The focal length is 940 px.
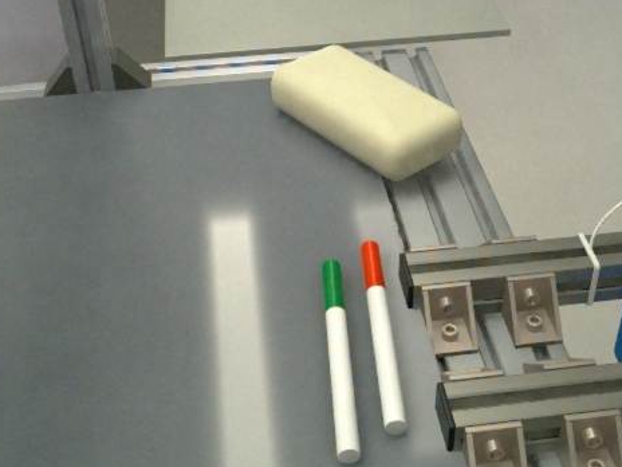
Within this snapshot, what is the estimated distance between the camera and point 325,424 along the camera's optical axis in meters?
0.482

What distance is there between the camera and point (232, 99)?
73.4cm

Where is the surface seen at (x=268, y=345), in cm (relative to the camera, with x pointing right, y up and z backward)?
(-2.4, -6.3, -52.7)

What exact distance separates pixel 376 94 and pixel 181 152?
14.6cm

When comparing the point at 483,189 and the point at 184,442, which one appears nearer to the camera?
the point at 184,442

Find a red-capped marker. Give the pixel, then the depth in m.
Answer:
[374, 290], 0.542 m

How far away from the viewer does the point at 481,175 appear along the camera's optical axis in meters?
0.669

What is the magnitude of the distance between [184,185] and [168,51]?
196 millimetres

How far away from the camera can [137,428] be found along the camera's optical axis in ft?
1.591

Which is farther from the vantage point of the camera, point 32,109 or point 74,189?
point 32,109

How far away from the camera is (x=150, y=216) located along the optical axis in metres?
0.622

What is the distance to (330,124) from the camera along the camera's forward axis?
661 millimetres

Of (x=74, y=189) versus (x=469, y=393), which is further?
(x=74, y=189)

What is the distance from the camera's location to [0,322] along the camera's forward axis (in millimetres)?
550

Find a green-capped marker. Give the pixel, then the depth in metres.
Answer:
[333,299], 0.537 metres

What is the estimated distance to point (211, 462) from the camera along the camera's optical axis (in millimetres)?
467

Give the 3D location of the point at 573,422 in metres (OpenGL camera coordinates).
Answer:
(0.129, -0.093, -0.456)

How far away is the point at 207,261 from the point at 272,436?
0.478 feet

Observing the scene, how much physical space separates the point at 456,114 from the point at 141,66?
0.898ft
